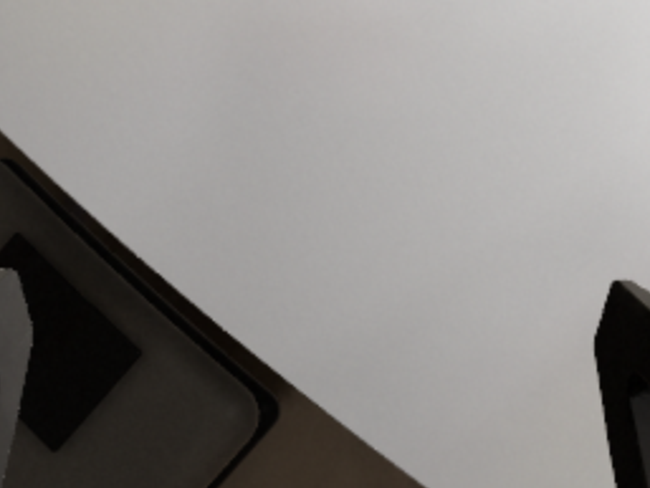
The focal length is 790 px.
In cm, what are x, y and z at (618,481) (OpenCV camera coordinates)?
(4.3, 3.7, 10.9)

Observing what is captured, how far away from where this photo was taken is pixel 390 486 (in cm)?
96.3

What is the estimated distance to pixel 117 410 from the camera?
0.796m

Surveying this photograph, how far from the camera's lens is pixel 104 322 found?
80.5 cm

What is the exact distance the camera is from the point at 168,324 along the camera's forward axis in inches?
32.93

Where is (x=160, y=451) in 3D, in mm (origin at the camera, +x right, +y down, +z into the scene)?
(-166, 218, 786)

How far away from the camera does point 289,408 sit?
3.238 ft

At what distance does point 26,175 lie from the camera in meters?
0.949

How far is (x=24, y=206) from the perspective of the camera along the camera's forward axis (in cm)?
84.9

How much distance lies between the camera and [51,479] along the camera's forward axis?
2.578ft

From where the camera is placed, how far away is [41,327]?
2.648 ft

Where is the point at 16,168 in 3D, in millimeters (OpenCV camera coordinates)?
(-393, -88, 948)
